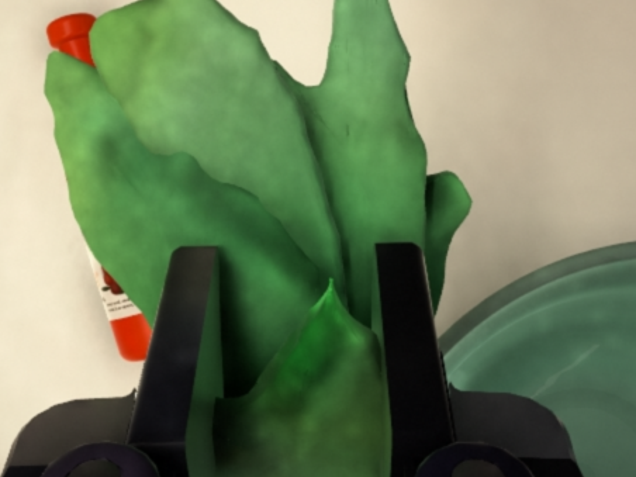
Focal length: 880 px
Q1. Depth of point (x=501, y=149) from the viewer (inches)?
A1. About 11.8 inches.

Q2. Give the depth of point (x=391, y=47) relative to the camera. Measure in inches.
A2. About 4.9 inches.

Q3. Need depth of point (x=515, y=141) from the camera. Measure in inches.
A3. About 11.8 inches.

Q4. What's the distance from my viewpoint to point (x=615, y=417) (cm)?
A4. About 29.4 centimetres.

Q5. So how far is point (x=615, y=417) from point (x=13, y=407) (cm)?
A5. About 20.4 centimetres.

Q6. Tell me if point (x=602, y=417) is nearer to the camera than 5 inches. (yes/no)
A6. No.

